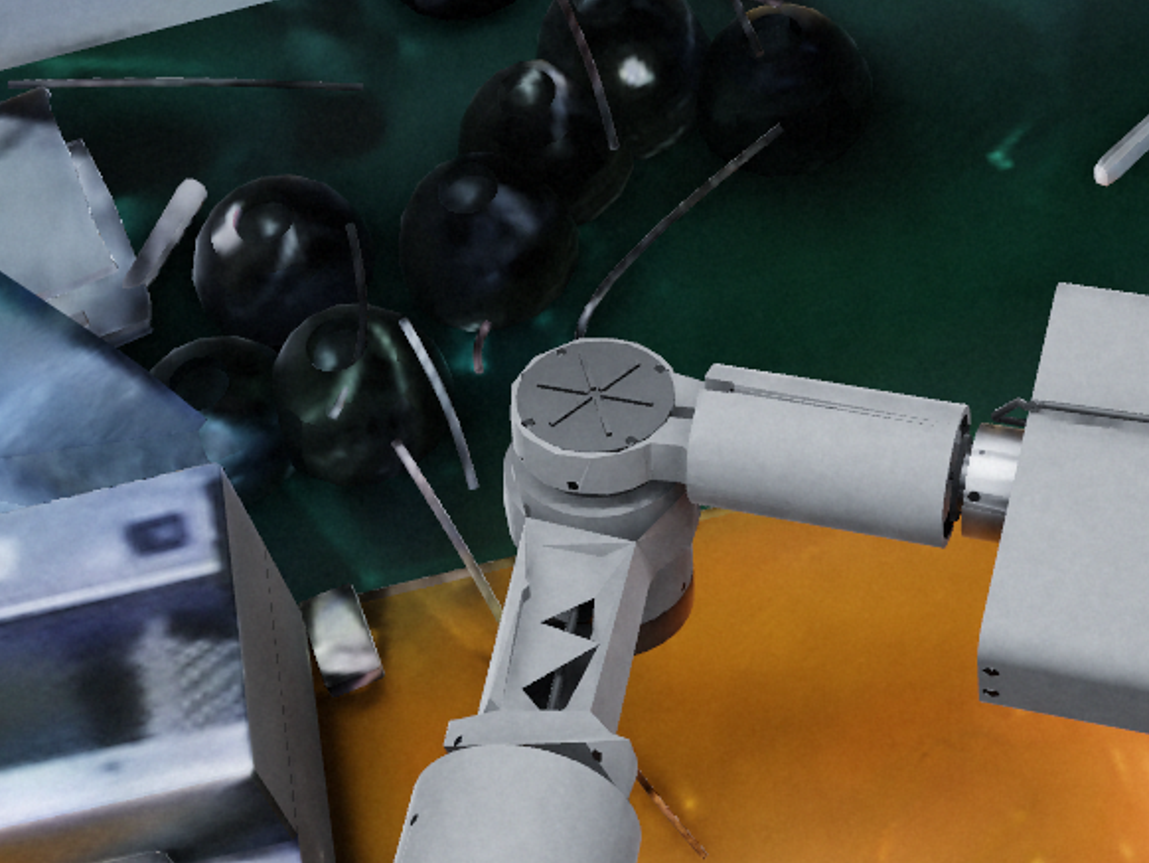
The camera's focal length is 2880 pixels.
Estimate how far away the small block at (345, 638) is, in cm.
114.2
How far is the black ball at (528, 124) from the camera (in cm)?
128.5
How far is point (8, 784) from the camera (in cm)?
102.1
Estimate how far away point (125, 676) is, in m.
1.03
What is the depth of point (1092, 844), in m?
1.07
